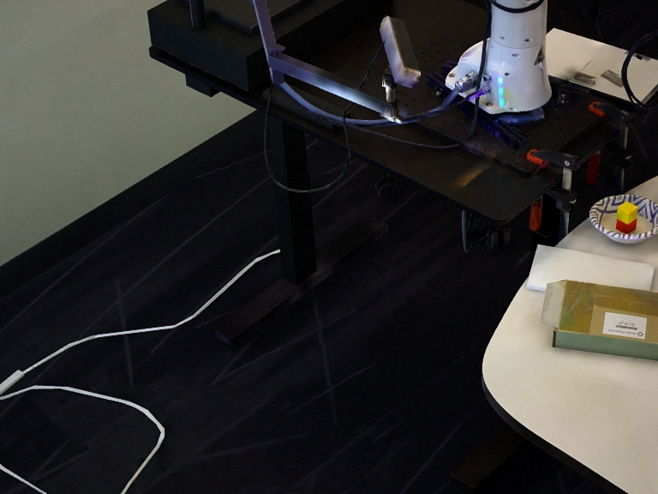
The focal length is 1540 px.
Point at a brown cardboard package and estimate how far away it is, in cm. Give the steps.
Position in the image: (598, 322)
Edge pixels: (597, 353), (605, 285)
Span in pixels = √((605 - 597)² + (353 - 285)²) = 68 px
Physical span ≈ 13.4 cm
Distance from the camera = focal length × physical span / span in pixels = 1540 × 13.4 / 68 = 303.5 cm
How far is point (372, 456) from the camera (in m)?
3.706
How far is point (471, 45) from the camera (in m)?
3.446
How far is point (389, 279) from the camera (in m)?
4.211
